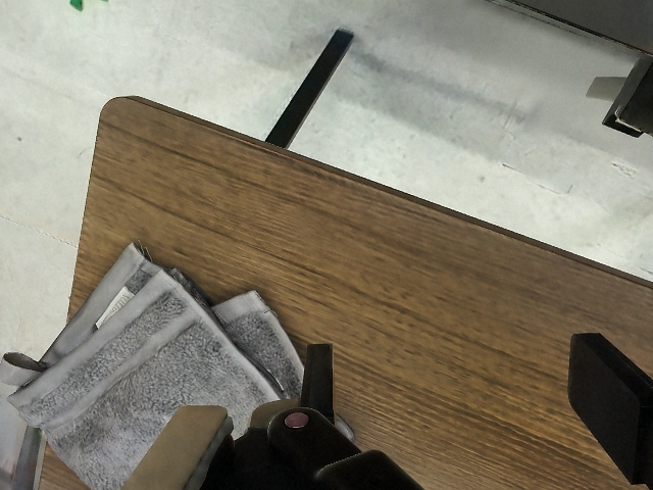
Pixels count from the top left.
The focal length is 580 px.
Looking at the spot at pixel (57, 198) and the spot at pixel (328, 438), the one further back is the spot at pixel (57, 198).
Looking at the spot at pixel (10, 426) and the spot at pixel (213, 242), the one further back is the spot at pixel (10, 426).
Relative to the camera, the spot at pixel (479, 398) sits at a depth of 349 mm.
From the lens, the spot at pixel (366, 210) is about 331 mm away.
Relative to the camera, the spot at pixel (243, 387) sits at a depth of 361 mm.
The direct distance between the spot at pixel (243, 387) and the spot at pixel (328, 438) works out to 261 mm.
Between the spot at pixel (479, 398) and the spot at pixel (366, 210), the distance is 131 mm.
